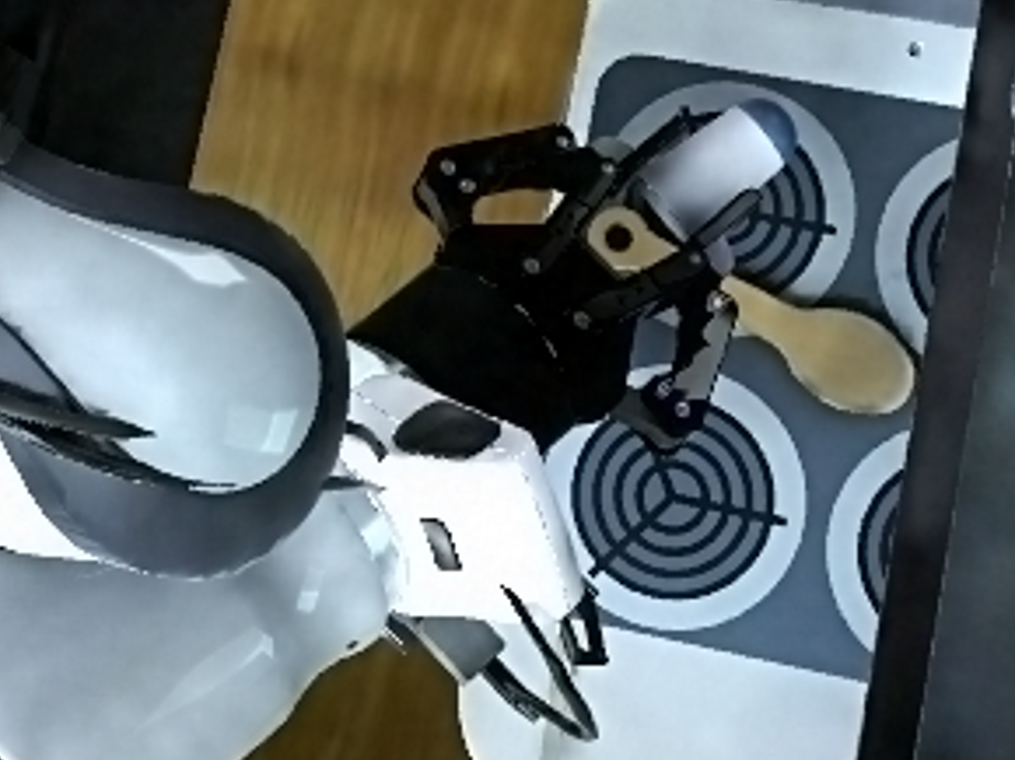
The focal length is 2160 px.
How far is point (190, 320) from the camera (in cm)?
54.7
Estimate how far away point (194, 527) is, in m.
0.551
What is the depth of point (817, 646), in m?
0.951
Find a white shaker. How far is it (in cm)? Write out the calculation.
Pixel: (708, 180)
Opposite edges: (655, 210), (788, 115)
Apparent span = sqrt((788 - 655)**2 + (210 - 115)**2) = 163 px
Actual span ~ 6.1 cm
Depth = focal length * actual span / apparent span = 2160 * 6.1 / 163 = 80.8 cm
